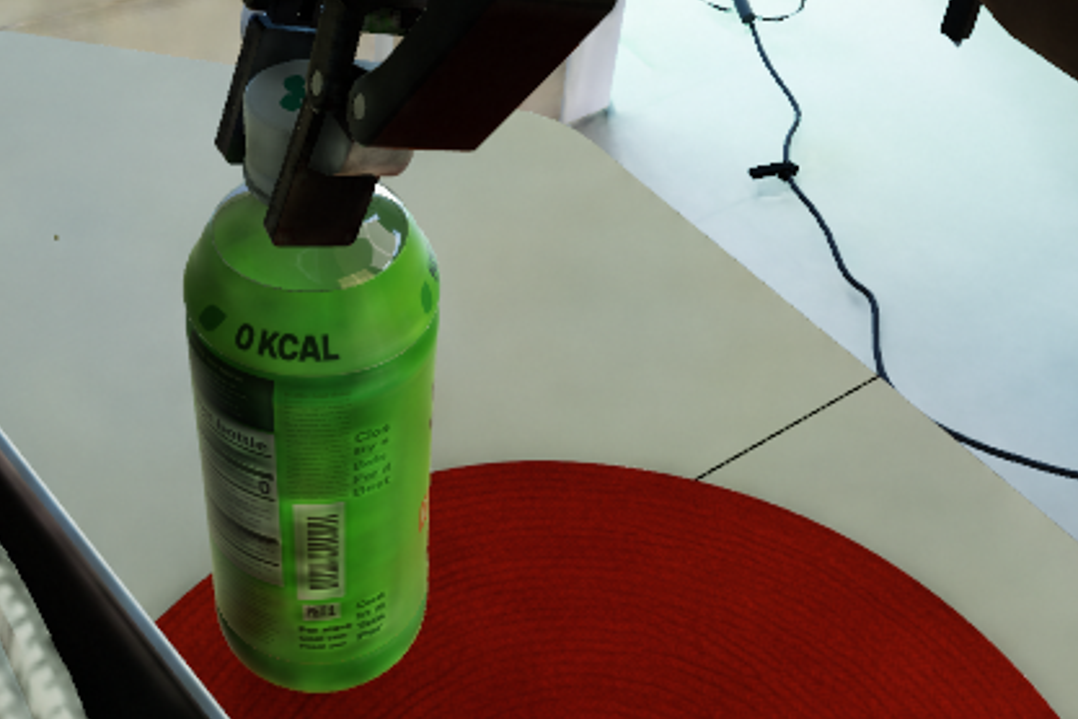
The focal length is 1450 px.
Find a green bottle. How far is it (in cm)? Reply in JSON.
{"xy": [355, 389], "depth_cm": 35.8}
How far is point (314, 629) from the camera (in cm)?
42.5
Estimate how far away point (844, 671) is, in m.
0.530
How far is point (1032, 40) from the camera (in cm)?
83.7
